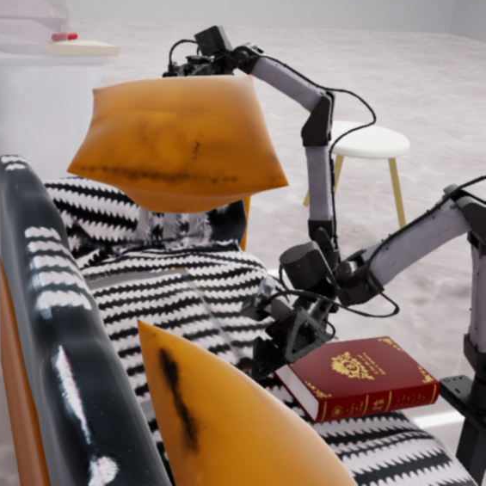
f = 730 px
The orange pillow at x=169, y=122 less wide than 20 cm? No.
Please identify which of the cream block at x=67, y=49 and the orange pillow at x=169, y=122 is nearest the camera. orange pillow
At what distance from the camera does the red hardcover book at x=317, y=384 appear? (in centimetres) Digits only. 135
